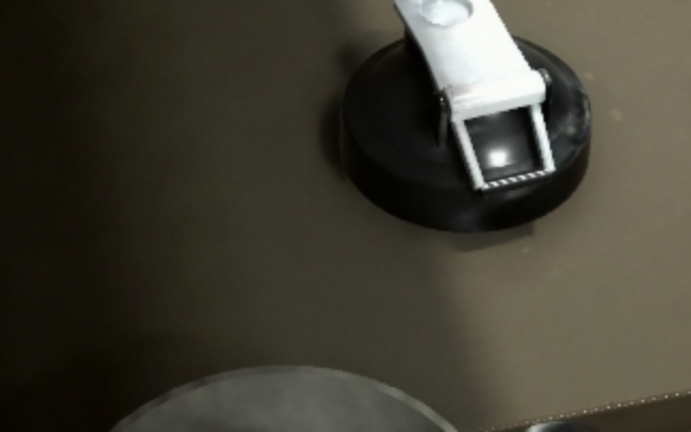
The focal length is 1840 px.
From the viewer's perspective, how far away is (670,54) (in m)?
0.74

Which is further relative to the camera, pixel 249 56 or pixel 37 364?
pixel 249 56

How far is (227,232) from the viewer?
0.67 m

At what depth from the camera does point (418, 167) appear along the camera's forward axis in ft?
2.17

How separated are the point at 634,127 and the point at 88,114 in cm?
21.2

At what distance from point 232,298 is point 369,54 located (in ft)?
0.47

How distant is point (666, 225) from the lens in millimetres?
673

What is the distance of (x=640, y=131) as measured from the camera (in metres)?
0.71

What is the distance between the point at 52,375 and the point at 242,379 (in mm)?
97

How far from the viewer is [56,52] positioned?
2.451 feet

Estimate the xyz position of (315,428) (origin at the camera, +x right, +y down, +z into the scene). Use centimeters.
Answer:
(-0.9, 6.5, 56.6)

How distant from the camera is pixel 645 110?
71.9 centimetres

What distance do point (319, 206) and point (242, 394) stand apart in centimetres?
13.8

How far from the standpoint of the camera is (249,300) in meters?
0.65

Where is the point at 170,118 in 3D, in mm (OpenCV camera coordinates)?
(-68, -38, 717)

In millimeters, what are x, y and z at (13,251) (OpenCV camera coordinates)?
(-119, 13, 666)

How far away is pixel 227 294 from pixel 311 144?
8.3 centimetres

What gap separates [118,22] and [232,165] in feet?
0.33

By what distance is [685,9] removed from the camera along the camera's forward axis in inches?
30.12
